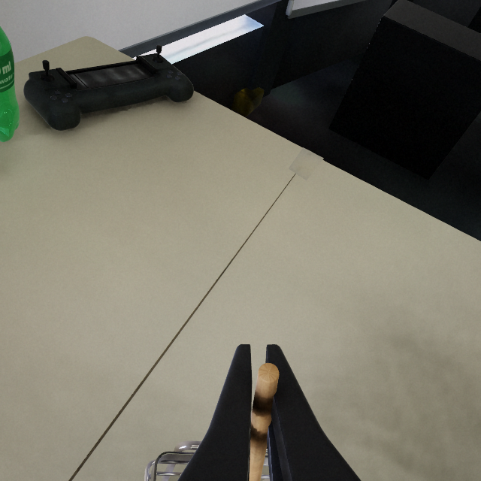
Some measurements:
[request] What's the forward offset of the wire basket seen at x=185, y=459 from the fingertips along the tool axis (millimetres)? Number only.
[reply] 19
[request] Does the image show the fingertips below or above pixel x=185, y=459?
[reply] above
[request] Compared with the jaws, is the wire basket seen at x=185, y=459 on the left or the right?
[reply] left
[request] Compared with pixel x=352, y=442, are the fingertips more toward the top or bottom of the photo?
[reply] top
